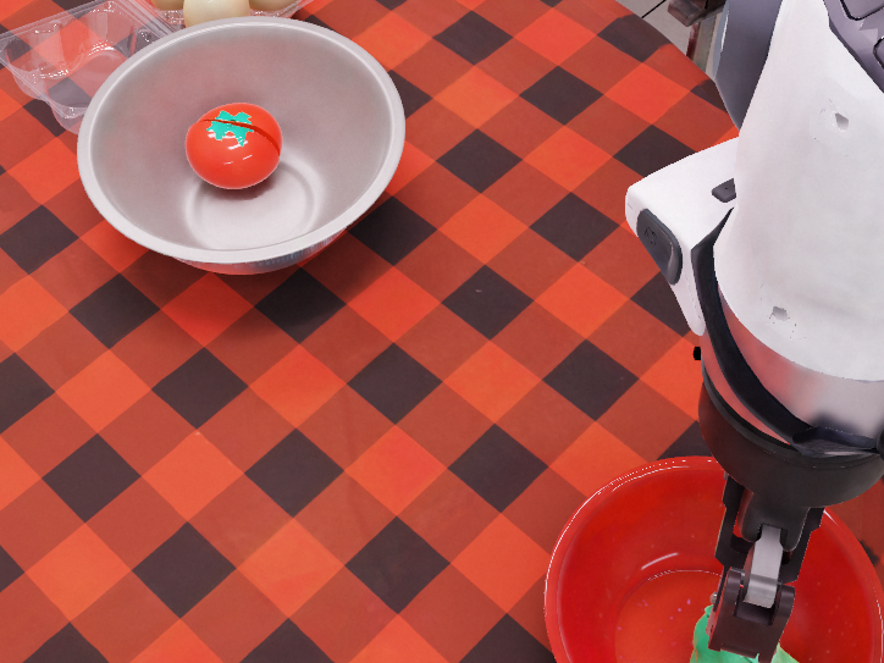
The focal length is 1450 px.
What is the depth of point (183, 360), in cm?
86.4
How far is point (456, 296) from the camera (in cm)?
88.3
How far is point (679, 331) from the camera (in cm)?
86.0
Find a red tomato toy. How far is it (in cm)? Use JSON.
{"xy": [226, 161], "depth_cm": 91.0}
